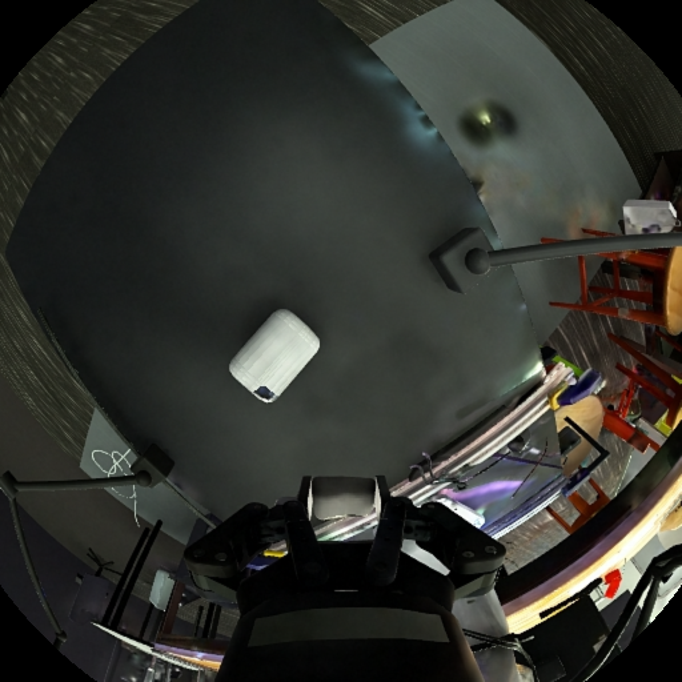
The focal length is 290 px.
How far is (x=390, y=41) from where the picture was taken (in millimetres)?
744

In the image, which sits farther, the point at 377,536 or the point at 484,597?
the point at 484,597

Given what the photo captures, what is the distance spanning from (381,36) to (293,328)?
4.579 ft

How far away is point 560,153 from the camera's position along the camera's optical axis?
2.948 feet

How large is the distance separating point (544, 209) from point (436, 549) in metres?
1.42

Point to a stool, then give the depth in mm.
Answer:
[622, 344], 1084 mm

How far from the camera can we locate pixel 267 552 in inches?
15.90

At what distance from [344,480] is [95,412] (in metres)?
1.79

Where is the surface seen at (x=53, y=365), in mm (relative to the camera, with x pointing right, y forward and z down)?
(-1724, 1118, 148)

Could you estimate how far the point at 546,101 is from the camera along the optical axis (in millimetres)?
808

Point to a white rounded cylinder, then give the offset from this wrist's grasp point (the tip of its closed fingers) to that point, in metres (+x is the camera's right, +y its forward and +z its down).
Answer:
(260,373), offset (-0.072, 0.059, -0.075)

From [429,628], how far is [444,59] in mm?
1546

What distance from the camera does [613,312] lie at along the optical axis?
0.74 meters

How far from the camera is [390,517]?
125mm

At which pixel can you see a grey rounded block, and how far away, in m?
(337, 492), 0.170 m

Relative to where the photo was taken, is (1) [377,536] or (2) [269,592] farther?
(1) [377,536]

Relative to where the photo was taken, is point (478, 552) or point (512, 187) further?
point (512, 187)

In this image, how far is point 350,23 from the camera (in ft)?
2.31

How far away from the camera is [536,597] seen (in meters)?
0.35

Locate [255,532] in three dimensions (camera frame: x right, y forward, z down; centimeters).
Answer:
(-4.6, 12.7, 10.2)
